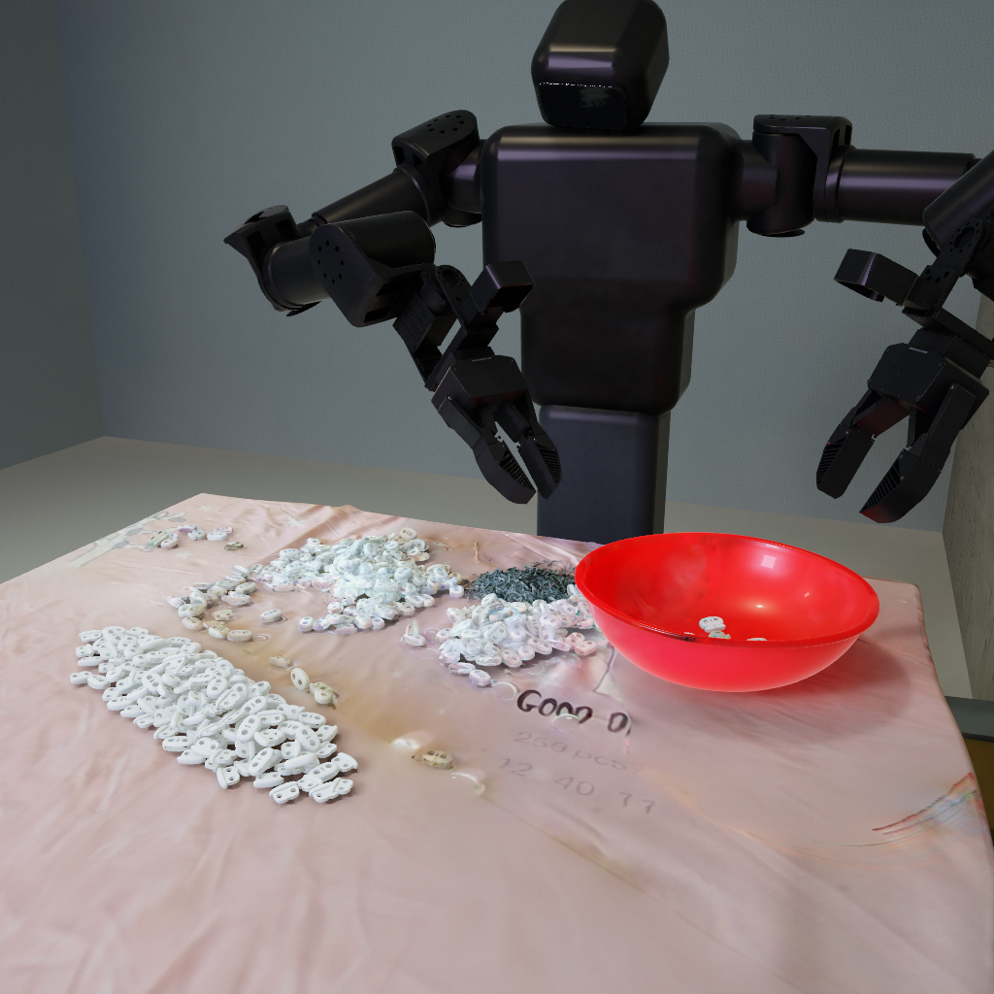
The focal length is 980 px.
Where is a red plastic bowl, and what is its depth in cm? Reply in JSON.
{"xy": [812, 627], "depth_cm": 89.3}
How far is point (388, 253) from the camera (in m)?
1.024
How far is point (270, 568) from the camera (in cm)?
106.2
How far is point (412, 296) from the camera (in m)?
1.028
